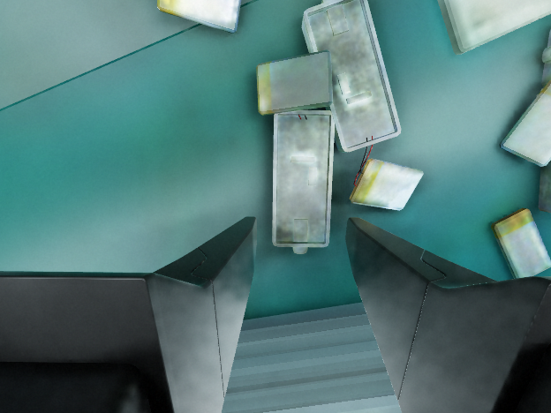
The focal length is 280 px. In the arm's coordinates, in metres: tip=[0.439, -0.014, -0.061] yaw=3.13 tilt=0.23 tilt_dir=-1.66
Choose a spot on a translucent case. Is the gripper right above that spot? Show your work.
Translucent case: at (299, 133)
Where the gripper would land: (298, 221)
Error right in the image ≈ 0.000 m
Error up in the image ≈ 0.038 m
Image right, in the arm's axes = (cos(yaw), sin(yaw)) = (cos(3.13), sin(3.13)) = (-1.000, 0.012)
Image up, in the arm's axes = (-sin(yaw), cos(yaw)) = (-0.012, -1.000)
Move = error right × image right + error up × image up = 0.000 × (-1.000, 0.012) + 0.038 × (-0.012, -1.000) = (0.000, -0.038) m
Goal = tip + move = (0.439, -0.014) + (0.000, -0.038) = (0.439, -0.052) m
Length of the move = √(0.000² + (-0.038)²) = 0.038 m
Lined up (within 0.02 m)? 0.038 ≥ 0.02, so no
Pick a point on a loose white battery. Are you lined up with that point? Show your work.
Loose white battery: at (508, 232)
Where the gripper would land: (298, 221)
Error right in the image ≈ 0.099 m
Error up in the image ≈ -0.006 m
Image right, in the arm's axes = (cos(yaw), sin(yaw)) = (cos(3.13), sin(3.13)) = (-1.000, 0.012)
Image up, in the arm's axes = (-sin(yaw), cos(yaw)) = (-0.012, -1.000)
Move = error right × image right + error up × image up = 0.099 × (-1.000, 0.012) + (-0.006) × (-0.012, -1.000) = (-0.099, 0.007) m
Goal = tip + move = (0.439, -0.014) + (-0.099, 0.007) = (0.340, -0.007) m
Length of the move = √((-0.099)² + 0.007²) = 0.099 m
Lined up (within 0.02 m)? 0.099 ≥ 0.02, so no
